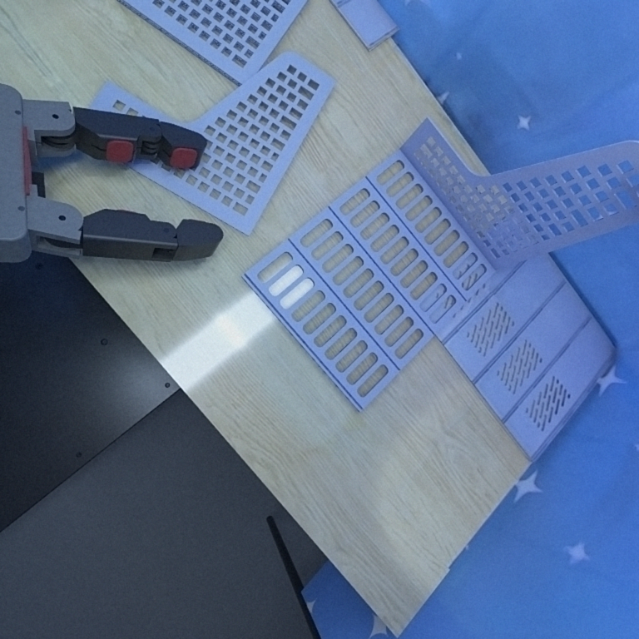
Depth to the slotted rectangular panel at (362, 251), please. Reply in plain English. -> Somewhere near 58.4 cm.
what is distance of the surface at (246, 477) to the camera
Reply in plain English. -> 121.9 cm or so.
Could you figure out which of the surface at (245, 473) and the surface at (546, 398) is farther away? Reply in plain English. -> My answer is the surface at (245, 473).
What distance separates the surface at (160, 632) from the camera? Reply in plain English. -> Close to 111.1 cm.
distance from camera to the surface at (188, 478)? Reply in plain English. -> Estimated at 117.2 cm.
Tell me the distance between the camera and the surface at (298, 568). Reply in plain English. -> 123.4 cm or so.
